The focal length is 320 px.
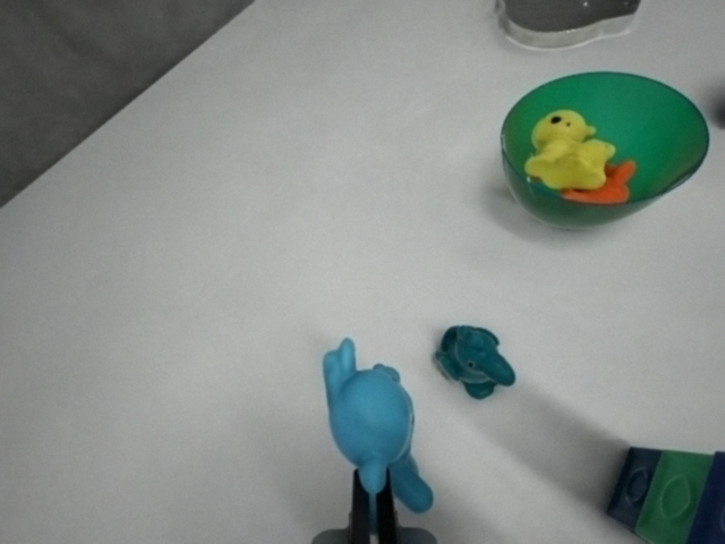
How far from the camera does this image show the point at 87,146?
2.093 ft

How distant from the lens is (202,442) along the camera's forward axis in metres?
0.333

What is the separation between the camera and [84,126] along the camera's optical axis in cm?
64.2

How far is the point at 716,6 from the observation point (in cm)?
40.8

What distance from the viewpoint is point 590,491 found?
0.245 m

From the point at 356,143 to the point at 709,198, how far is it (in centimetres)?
39.1

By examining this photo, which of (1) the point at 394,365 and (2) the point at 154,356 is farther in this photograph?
(2) the point at 154,356

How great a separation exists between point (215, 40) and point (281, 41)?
0.587 feet

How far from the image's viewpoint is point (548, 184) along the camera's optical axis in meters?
0.307

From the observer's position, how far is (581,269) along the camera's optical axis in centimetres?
31.4

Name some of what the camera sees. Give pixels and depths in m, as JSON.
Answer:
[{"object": "light blue toy", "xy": [367, 399], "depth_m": 0.133}, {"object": "dark teal toy", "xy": [465, 348], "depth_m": 0.252}]

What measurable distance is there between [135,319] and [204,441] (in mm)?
198

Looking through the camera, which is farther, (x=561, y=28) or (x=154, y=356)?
(x=561, y=28)

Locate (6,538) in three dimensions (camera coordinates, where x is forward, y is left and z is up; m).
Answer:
(0.341, 0.374, -0.280)

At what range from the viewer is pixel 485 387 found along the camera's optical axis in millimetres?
284

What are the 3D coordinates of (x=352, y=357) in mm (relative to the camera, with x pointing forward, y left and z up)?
(148, 4, -39)

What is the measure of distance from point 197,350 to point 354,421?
31.6 centimetres

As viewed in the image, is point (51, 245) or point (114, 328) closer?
point (114, 328)
